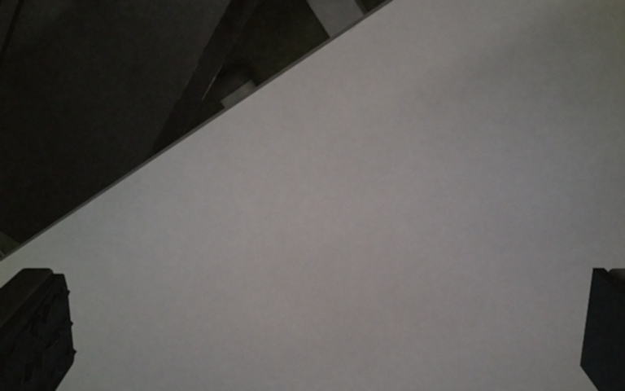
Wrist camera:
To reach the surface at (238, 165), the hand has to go left.
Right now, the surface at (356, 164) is 26.5 cm from the gripper tips.
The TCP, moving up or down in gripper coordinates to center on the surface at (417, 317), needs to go 14.1 cm down.
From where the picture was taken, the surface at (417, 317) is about 42.1 cm away.
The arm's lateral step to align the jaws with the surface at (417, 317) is 6.4 cm to the right.
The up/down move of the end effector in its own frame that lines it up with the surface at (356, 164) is 3.7 cm down.
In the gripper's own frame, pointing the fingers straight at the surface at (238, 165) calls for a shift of 4.9 cm to the left and 4.2 cm down.
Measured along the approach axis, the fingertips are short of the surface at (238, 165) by 27.8 cm.
